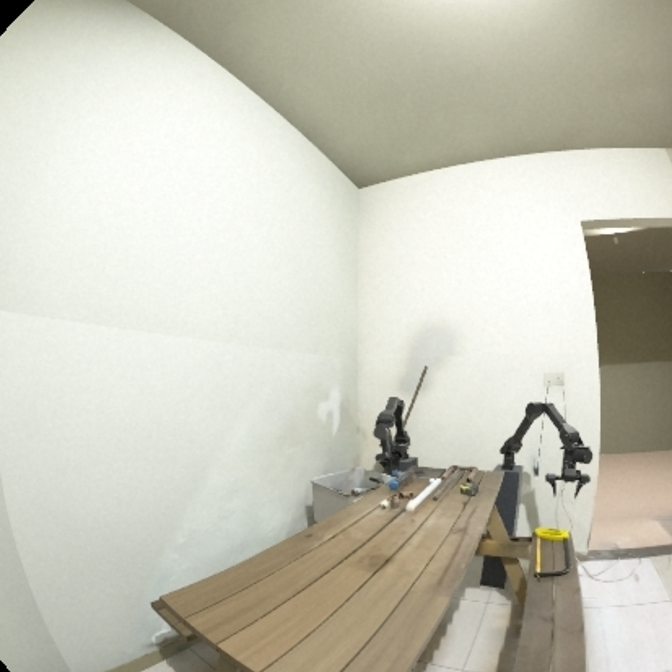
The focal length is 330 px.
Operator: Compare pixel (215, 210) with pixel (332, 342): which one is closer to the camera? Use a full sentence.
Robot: From the camera's viewpoint, the closer of pixel (215, 210) and pixel (332, 342) is pixel (215, 210).
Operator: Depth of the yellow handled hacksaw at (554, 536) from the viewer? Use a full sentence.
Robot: From the viewpoint of this photo, the yellow handled hacksaw at (554, 536) is 100.9 centimetres away.
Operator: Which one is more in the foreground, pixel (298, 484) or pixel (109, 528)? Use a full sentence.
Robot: Of pixel (298, 484) and pixel (109, 528), the lower depth value goes to pixel (109, 528).
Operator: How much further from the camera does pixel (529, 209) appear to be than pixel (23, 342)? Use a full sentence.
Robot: The depth of pixel (529, 209) minus the depth of pixel (23, 342) comes out to 109.3 centimetres.
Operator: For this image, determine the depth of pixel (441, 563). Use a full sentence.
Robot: The depth at pixel (441, 563) is 63.7 centimetres.
